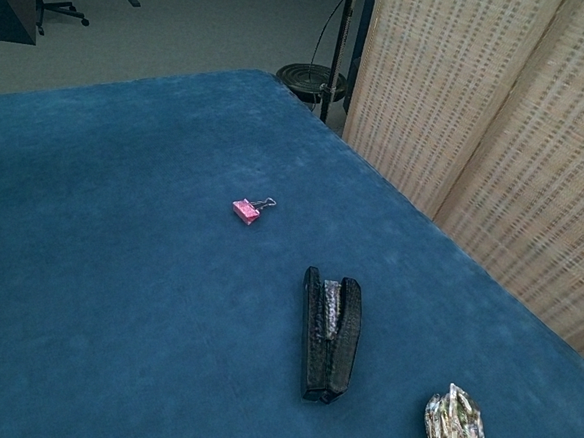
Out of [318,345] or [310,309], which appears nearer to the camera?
[318,345]

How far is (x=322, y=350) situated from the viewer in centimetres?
28.4

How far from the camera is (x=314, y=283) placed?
1.082 ft

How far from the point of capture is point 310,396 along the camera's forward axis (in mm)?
268

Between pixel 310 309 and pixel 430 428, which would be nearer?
pixel 430 428

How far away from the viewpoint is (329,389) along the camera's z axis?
0.874 ft

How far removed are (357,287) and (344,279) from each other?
0.016m

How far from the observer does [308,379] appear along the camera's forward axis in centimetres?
26.5

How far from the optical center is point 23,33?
16.4 centimetres

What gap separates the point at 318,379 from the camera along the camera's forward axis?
26.6 cm

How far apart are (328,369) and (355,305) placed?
0.071 m

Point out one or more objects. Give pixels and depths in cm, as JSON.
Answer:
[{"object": "black stapler", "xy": [324, 325], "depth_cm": 30.0}, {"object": "pink binder clip", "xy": [243, 213], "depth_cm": 40.7}]

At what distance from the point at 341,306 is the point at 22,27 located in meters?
0.306

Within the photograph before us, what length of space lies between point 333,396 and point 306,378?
1.02 inches

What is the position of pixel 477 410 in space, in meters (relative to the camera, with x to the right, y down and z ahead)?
(0.145, 0.149, 0.257)

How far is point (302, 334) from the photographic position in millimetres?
315

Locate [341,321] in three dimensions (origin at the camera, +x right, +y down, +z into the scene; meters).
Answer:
(0.047, 0.097, 0.312)
